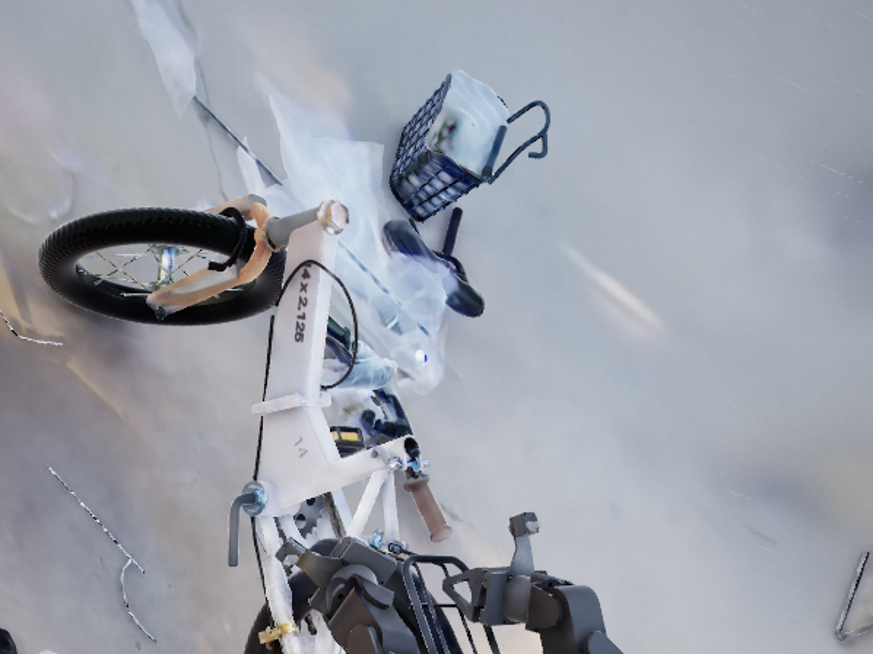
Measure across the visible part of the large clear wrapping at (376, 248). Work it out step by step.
Actual size ≈ 41.8 cm
Endpoints: (274, 116), (446, 337)
Apparent size = √((446 − 274)² + (337 − 116)²) = 280 px
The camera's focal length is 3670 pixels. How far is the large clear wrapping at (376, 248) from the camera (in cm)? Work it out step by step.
Depth = focal length × actual size ÷ apparent size = 3670 × 41.8 ÷ 280 = 547.9 cm
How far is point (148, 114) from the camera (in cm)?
526.6
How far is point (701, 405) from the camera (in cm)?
590.5
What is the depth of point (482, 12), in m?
6.081
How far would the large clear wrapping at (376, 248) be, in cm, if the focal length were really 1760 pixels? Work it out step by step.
Depth = focal length × actual size ÷ apparent size = 1760 × 41.8 ÷ 280 = 262.7 cm
